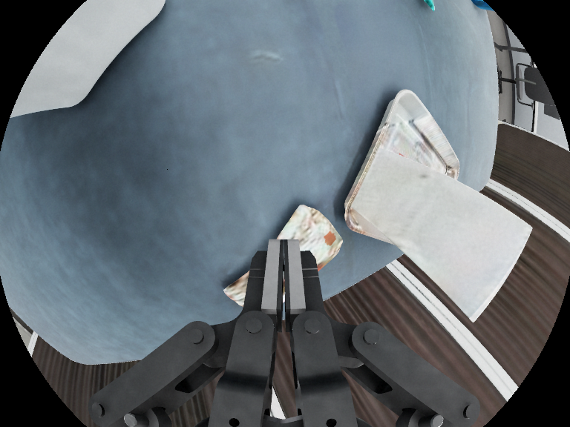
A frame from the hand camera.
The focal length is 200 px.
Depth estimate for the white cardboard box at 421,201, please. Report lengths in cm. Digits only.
15.7
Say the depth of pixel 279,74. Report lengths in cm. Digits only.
14.5
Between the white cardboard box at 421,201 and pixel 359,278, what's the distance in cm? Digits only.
21.5
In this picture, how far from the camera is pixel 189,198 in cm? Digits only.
17.0
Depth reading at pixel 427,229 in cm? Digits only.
14.7
